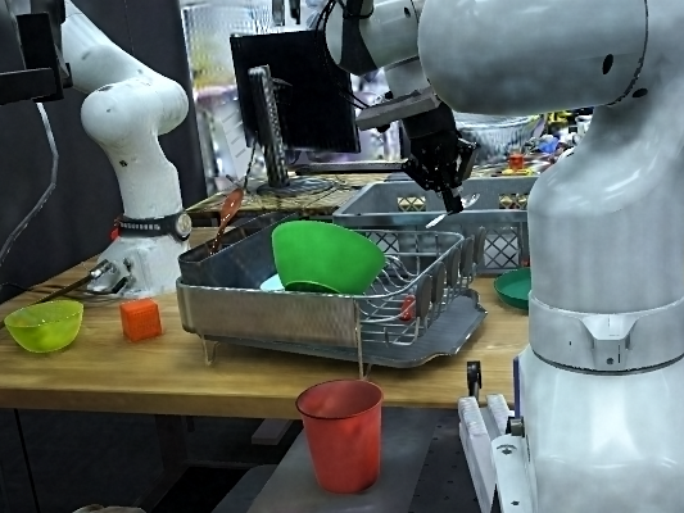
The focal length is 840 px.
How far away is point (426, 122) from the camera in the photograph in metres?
1.215

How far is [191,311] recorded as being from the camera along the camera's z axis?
1.186 m

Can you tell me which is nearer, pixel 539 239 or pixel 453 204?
pixel 539 239

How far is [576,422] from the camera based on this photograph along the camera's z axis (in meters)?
0.563

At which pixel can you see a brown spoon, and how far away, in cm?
[231,209], 130.6 cm

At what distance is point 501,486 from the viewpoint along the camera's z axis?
2.060 ft

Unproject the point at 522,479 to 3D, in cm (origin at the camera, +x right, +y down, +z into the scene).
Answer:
(13.6, 16.8, 63.4)

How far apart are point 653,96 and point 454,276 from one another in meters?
0.628

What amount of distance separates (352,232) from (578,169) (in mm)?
508

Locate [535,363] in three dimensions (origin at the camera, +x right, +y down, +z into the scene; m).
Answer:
(0.143, 0.079, 0.622)

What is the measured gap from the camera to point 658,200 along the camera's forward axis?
1.846ft

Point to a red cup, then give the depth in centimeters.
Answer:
(342, 454), 74.2 centimeters

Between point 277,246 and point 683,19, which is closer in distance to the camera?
point 683,19

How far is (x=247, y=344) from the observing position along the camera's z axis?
3.864 feet

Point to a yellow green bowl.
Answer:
(48, 335)

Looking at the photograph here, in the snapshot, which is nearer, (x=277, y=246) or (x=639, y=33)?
(x=639, y=33)

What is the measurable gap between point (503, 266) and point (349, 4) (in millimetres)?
612

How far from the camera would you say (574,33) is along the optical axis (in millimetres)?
522

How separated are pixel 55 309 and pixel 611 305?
1.058 metres

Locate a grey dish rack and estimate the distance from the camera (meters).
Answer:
(392, 344), 1.087 meters

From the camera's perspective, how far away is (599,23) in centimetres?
52.4

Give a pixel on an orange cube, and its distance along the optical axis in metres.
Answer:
[134,314], 1.329 metres
